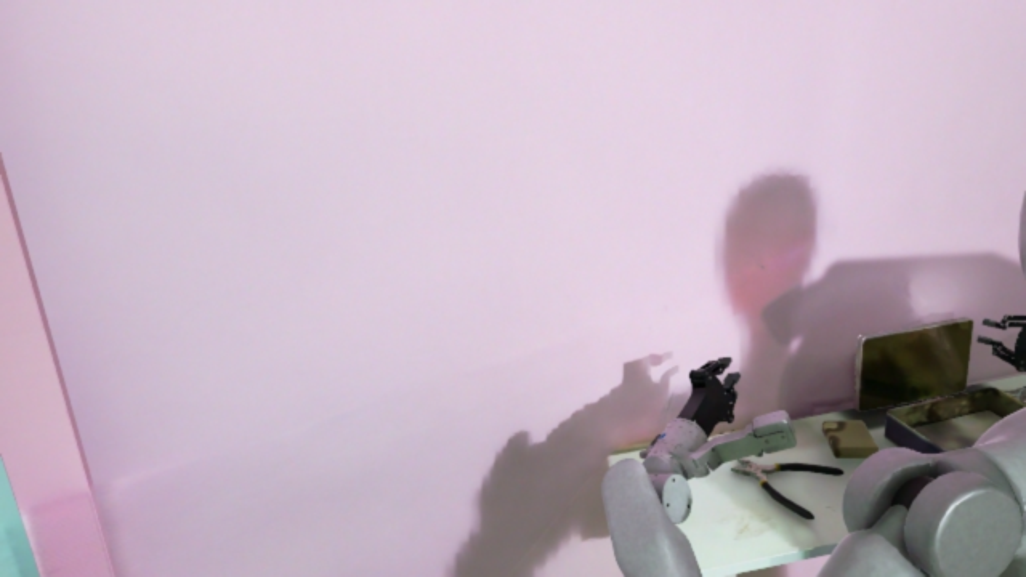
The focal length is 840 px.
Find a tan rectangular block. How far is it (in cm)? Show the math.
Position in the image: (845, 446)
Endpoints: (826, 439), (873, 439)
Span in pixels = 873 − 826 = 47 px
Actual span ≈ 7.3 cm
Distance from the camera = focal length × actual span ÷ span in pixels = 840 × 7.3 ÷ 47 = 130.5 cm
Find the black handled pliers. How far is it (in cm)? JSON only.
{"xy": [754, 470], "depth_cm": 132.6}
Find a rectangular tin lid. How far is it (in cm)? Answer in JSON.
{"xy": [901, 359], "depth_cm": 147.4}
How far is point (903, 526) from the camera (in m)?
0.760
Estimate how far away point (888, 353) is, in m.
1.463
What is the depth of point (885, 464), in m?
0.795
